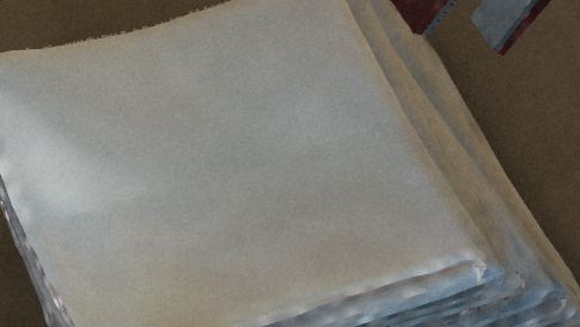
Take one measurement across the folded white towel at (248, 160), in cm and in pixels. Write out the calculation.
Real span: about 15.5 cm
Endpoints: (12, 237), (402, 111)
Span in pixels = sqrt((402 - 12)^2 + (237 - 111)^2) = 410 px
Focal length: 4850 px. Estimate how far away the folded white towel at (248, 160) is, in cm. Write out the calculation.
Depth = focal length * real span / span in pixels = 4850 * 15.5 / 410 = 183.4 cm
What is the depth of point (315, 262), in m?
1.746
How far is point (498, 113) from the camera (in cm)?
190.2
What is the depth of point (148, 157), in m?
1.775
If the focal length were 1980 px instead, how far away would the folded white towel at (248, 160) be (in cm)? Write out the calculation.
Depth = focal length * real span / span in pixels = 1980 * 15.5 / 410 = 74.9 cm
